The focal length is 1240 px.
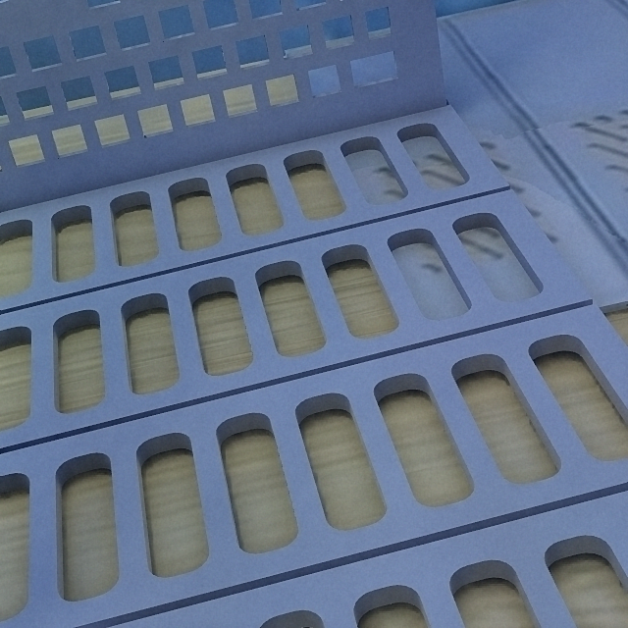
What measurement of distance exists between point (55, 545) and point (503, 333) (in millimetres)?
145

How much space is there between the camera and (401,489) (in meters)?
0.325

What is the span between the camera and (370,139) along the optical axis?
1.649 feet

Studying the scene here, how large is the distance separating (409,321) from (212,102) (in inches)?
6.04

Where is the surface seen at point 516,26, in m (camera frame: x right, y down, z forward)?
(0.096, -0.136, 0.587)

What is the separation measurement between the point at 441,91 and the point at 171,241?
134 millimetres

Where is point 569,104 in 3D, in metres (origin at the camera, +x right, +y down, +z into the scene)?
(0.105, -0.086, 0.510)

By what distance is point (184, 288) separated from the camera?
1.403 feet

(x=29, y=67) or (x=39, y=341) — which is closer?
(x=39, y=341)

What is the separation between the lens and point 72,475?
36.3 cm

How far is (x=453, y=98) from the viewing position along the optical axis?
53.3 centimetres

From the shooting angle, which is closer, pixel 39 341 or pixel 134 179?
pixel 39 341

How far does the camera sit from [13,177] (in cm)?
49.5

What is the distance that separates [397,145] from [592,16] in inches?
6.03

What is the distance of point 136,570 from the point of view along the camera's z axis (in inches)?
12.48

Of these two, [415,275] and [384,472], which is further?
[415,275]

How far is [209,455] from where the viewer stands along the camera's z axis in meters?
0.350
